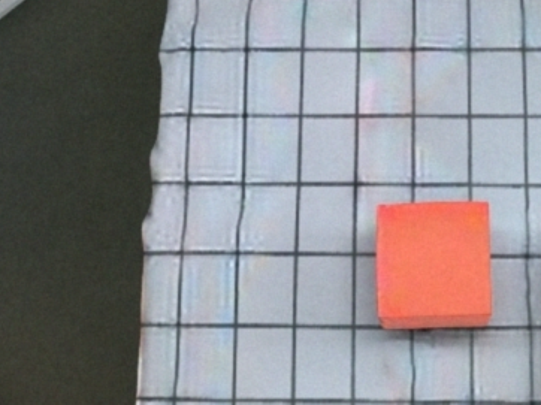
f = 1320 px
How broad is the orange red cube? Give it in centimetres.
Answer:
6.9cm.
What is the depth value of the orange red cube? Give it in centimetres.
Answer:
80.3cm.
